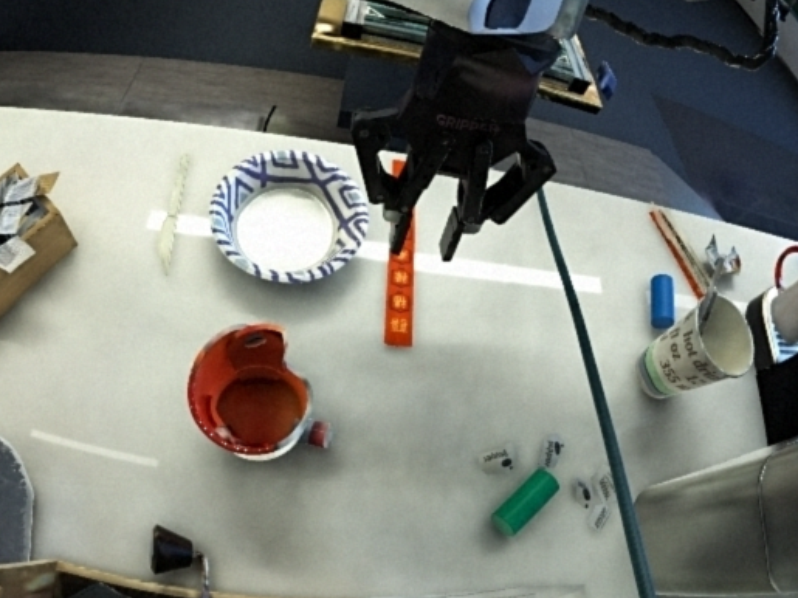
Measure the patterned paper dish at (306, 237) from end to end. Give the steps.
Actual size ≈ 15.0 cm
Endpoints: (209, 216), (368, 216)
Apparent size = 368 - 209 = 159 px
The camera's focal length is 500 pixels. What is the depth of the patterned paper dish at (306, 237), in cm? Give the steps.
Distance = focal length * actual size / apparent size = 500 * 15.0 / 159 = 47.2 cm
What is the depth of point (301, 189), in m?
0.521
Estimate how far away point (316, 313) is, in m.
0.452
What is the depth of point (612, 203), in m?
0.607
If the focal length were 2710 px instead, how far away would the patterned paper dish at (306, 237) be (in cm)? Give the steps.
Distance = focal length * actual size / apparent size = 2710 * 15.0 / 159 = 255.7 cm
